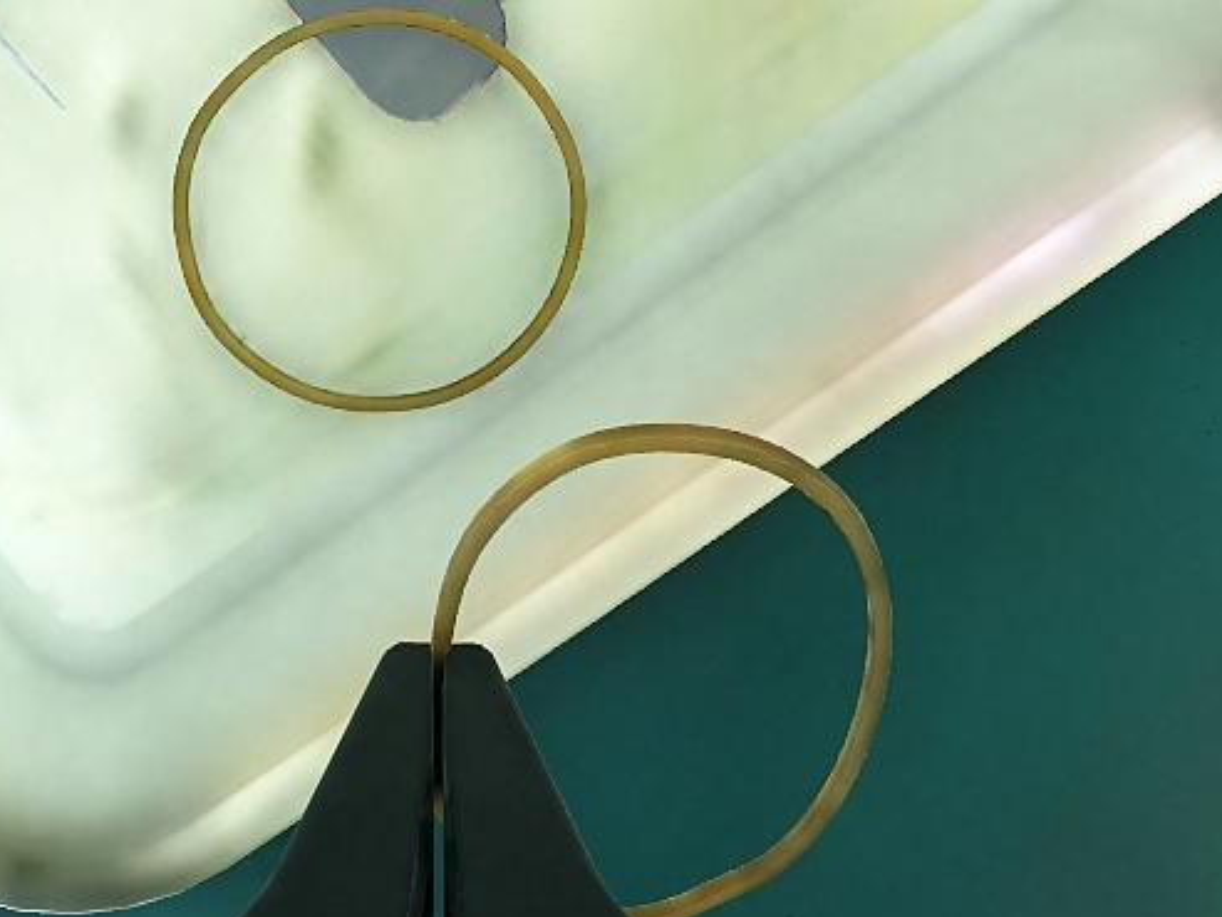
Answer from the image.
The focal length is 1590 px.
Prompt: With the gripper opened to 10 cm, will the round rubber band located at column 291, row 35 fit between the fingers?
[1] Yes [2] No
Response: 1

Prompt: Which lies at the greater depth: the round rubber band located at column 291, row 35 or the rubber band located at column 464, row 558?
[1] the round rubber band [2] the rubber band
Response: 1

